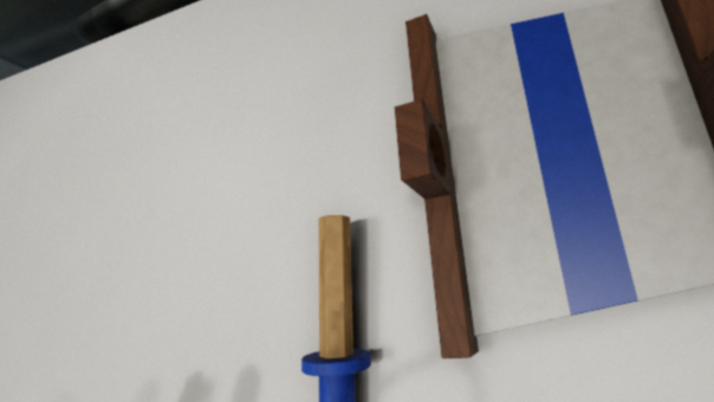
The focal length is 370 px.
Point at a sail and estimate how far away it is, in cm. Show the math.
Location: (523, 192)
Edges: (591, 7), (641, 300)
Size in the image = sqrt((641 - 591)**2 + (300 - 7)**2) = 297 px
Physical size ~ 9.8 cm
Depth = focal length * physical size / size in the image = 370 * 9.8 / 297 = 12.2 cm
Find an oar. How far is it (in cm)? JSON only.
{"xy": [337, 342], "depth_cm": 12.1}
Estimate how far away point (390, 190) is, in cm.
14.6
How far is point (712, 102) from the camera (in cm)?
10.1
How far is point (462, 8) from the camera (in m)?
0.153
